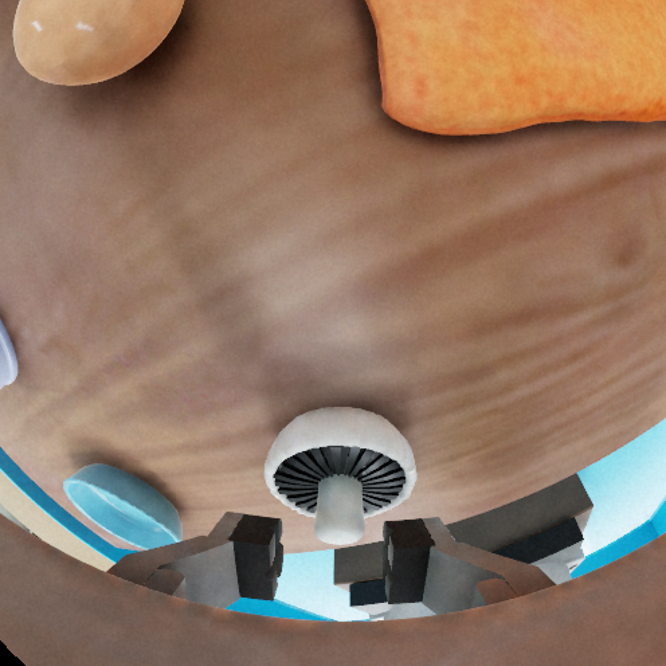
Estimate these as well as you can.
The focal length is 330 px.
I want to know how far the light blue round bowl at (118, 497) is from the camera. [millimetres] Roughly 111 mm
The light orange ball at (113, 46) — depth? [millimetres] Roughly 32 mm
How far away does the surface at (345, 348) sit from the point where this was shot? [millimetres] Roughly 87 mm
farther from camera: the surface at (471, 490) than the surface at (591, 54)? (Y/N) Y
